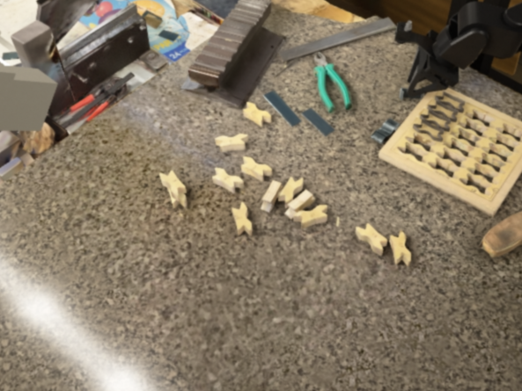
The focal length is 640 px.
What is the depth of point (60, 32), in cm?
116.1
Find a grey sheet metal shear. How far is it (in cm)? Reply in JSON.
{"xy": [95, 64], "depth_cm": 122.8}
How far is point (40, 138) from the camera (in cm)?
115.2
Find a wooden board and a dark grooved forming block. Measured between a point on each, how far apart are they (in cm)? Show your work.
Wooden board: pixel (439, 113), depth ≈ 118.9 cm
Dark grooved forming block: pixel (243, 56), depth ≈ 127.8 cm
Offset across the image ≈ 39.6 cm
Depth offset = 127.8 - 118.9 = 8.9 cm
Total distance = √(offset across the image² + depth offset²) = √(39.6² + 8.9²) = 40.6 cm
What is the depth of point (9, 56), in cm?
132.8
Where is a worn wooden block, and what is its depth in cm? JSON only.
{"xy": [519, 229], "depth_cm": 102.6}
